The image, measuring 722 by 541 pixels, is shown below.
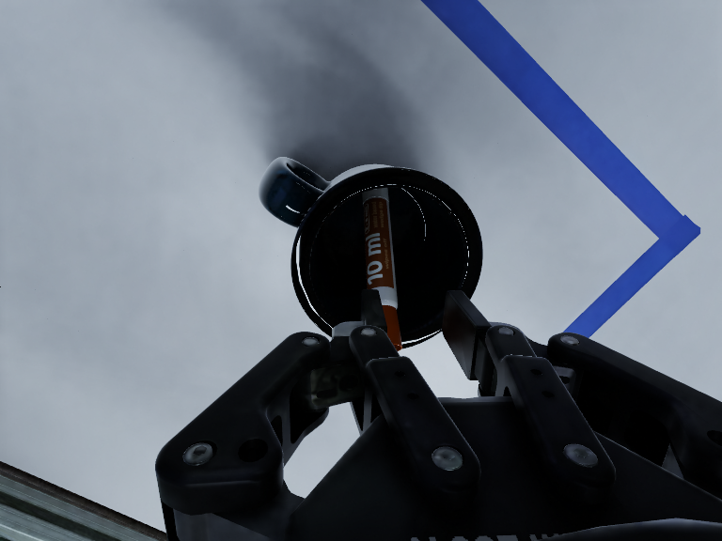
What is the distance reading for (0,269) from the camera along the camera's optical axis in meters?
0.29

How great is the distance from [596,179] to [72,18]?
37.1 cm

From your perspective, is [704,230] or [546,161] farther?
[704,230]

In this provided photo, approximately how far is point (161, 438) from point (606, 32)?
469 millimetres

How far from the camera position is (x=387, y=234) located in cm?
23.9

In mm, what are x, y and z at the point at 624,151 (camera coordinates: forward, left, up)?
(289, -196, 88)

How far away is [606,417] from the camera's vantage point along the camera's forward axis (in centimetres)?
12.0

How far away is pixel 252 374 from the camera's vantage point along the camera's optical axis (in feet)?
0.33

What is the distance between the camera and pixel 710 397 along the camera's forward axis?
9.7cm

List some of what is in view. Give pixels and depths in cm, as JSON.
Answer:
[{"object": "marker", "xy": [380, 235], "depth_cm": 23.6}]

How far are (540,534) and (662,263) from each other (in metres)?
0.34

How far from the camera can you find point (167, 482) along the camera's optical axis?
0.07 m

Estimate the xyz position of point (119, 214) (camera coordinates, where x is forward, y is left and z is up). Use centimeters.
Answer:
(28.1, 17.4, 4.0)

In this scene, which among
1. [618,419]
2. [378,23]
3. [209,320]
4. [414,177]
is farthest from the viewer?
[209,320]

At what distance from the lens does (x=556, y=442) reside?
0.249 feet

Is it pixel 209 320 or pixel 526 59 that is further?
pixel 209 320

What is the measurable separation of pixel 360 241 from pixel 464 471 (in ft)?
0.74

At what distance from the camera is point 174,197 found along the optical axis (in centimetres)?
27.9
